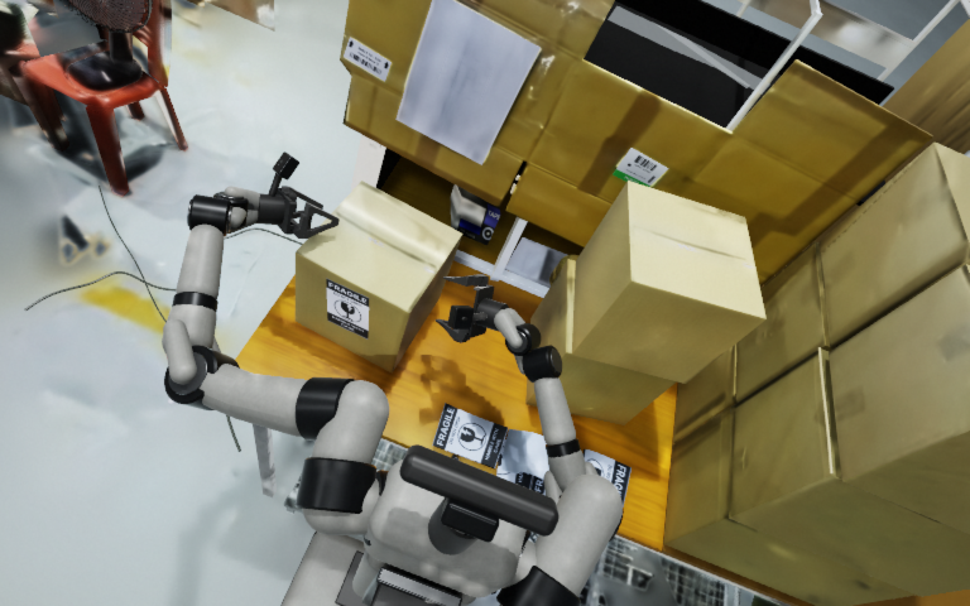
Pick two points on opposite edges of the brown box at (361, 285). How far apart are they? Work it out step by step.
Actual span ≈ 35.1 cm
Edges: (332, 340), (406, 203)
Span in the image = √((406 − 332)² + (340 − 203)²) = 156 px
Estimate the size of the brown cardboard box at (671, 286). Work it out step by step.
Actual span ≈ 40.1 cm
Edges: (576, 260), (765, 312)
Span in the image = √((765 − 576)² + (312 − 260)²) = 196 px
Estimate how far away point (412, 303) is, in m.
1.113
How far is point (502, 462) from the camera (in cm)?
124.4
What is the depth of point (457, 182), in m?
1.301
